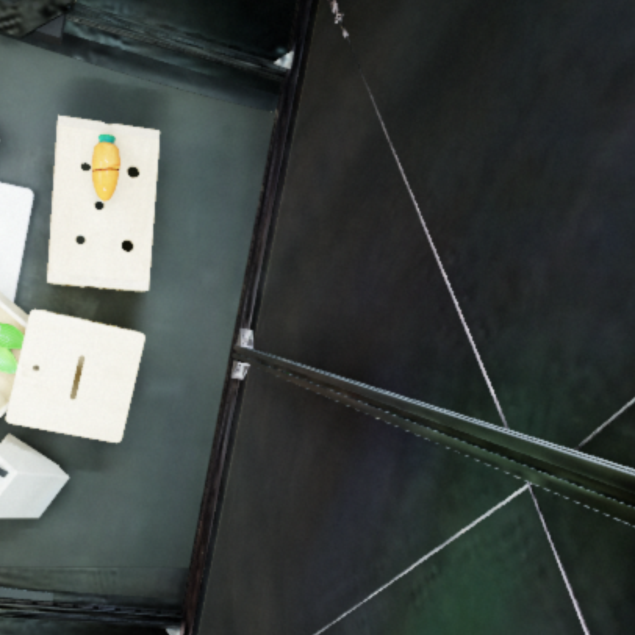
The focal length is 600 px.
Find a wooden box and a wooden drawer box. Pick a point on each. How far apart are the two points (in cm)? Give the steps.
Wooden box: at (75, 147), depth ~ 74.6 cm
Wooden drawer box: at (50, 383), depth ~ 77.5 cm
Offset across the image ~ 30.0 cm
Depth offset = 77.5 - 74.6 = 2.9 cm
Total distance = sqrt(offset across the image**2 + depth offset**2) = sqrt(30.0**2 + 2.9**2) = 30.1 cm
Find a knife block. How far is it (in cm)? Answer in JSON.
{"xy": [7, 499], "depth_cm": 76.4}
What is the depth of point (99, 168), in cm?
72.3
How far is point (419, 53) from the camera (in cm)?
54.9
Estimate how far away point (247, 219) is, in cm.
93.6
